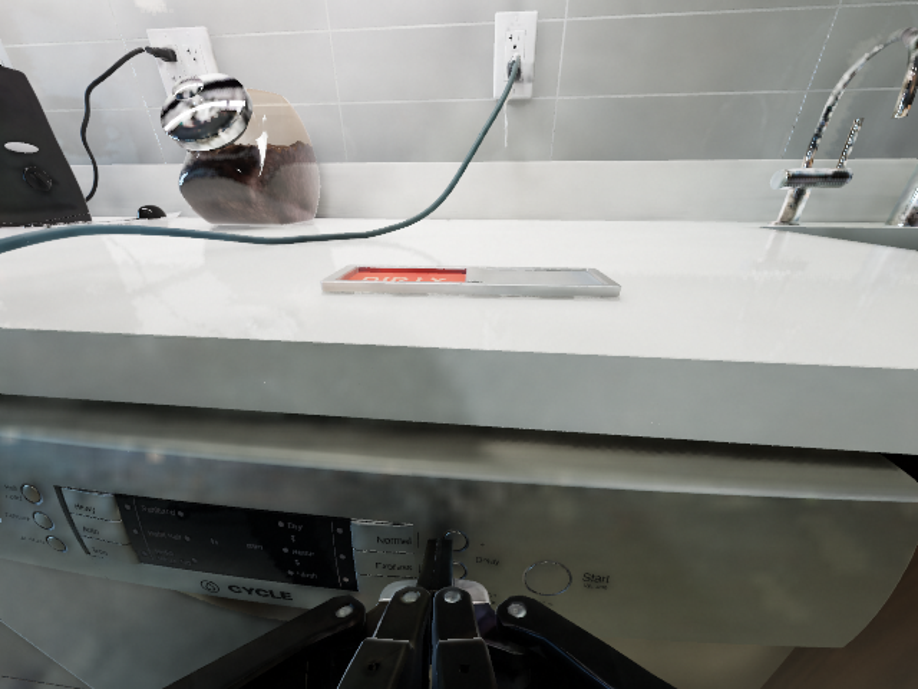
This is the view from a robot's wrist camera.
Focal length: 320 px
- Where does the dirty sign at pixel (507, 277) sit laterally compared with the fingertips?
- right 39 mm
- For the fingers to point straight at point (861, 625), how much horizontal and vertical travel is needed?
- right 192 mm, down 32 mm
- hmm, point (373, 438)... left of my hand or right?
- left
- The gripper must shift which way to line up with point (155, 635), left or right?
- left
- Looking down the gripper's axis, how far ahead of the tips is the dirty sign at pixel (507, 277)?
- roughly 49 mm
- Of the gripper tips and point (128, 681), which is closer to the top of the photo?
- the gripper tips
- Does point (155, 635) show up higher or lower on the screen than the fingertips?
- lower
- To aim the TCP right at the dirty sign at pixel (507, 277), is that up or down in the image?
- up
